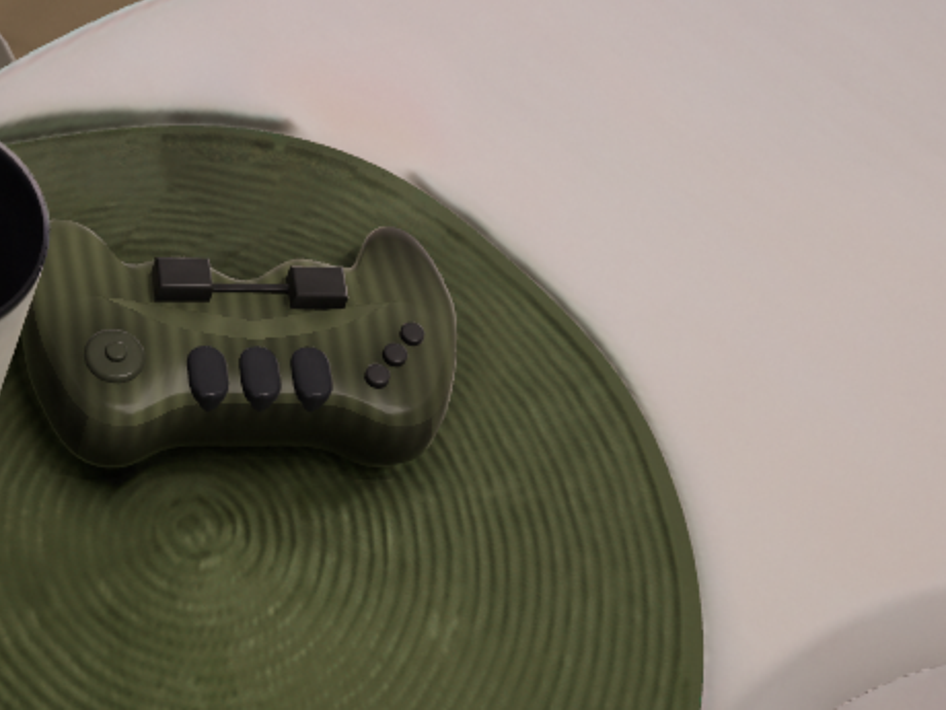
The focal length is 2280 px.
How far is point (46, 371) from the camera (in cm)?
80.9
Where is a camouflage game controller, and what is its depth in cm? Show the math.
Position in the image: (128, 324)
Edge pixels: (22, 342), (456, 350)
Span in pixels = √((456 − 22)² + (350 − 342)²) = 434 px
Actual span ≈ 15.8 cm
Depth = focal length × actual span ÷ span in pixels = 2280 × 15.8 ÷ 434 = 83.0 cm
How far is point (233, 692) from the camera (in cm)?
78.0
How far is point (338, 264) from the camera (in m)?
0.90
